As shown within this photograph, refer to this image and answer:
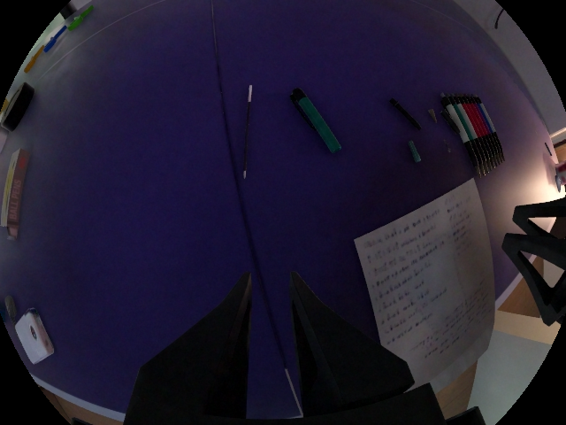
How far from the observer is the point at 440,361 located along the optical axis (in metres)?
0.16

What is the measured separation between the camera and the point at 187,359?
0.04 metres

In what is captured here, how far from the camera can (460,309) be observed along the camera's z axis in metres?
0.17

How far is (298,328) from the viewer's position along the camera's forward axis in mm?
86

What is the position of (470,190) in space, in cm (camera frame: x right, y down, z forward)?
(24.9, -2.9, 19.5)

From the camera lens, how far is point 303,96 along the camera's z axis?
0.18 meters

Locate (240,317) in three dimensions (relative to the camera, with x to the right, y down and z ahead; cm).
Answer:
(-1.5, 3.8, 6.7)

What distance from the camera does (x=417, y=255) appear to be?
0.580 ft

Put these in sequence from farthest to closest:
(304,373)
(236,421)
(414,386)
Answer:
(414,386) → (304,373) → (236,421)

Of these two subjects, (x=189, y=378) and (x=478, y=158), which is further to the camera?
(x=478, y=158)

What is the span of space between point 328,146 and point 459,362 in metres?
0.35

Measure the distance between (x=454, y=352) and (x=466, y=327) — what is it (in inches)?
1.51

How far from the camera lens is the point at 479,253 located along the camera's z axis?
0.18 m

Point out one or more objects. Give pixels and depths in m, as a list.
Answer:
- white pen (472, 157): 0.197 m
- green pen barrel (311, 112): 0.182 m

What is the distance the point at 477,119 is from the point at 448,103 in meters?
0.08

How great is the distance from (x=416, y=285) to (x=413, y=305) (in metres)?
0.02

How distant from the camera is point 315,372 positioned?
0.07m

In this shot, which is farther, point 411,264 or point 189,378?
point 411,264
